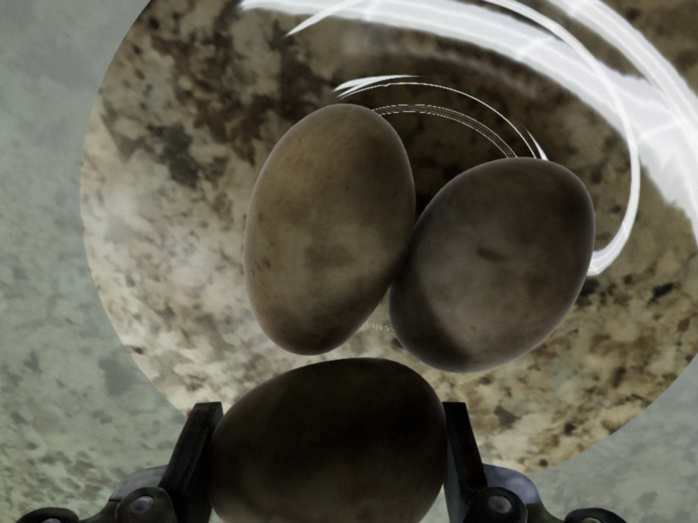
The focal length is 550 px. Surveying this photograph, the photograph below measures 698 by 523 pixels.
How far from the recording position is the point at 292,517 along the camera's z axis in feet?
0.44

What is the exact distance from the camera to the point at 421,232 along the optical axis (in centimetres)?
15.7

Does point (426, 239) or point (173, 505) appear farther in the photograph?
point (426, 239)

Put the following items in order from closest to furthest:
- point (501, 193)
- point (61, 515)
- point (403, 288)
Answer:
point (61, 515) → point (501, 193) → point (403, 288)

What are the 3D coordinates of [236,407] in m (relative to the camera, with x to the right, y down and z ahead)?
(-0.031, 0.040, 0.151)

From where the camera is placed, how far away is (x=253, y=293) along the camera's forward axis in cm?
15.9

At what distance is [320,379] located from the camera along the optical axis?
14.7 centimetres

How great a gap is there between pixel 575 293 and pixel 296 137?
8.5 cm

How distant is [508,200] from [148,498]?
111 mm

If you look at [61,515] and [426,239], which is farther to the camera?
[426,239]

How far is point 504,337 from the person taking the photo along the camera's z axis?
0.15 meters

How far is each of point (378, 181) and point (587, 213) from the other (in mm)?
55

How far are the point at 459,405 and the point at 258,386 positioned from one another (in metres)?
0.06

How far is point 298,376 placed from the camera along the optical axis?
15.1 centimetres

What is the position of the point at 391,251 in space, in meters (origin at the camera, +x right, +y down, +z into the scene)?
(0.012, -0.003, 0.149)

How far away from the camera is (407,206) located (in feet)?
0.49

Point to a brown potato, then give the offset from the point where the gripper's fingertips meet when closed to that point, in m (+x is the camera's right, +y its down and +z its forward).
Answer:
(512, 262), offset (0.047, -0.049, -0.037)

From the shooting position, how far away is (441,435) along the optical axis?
0.15 m
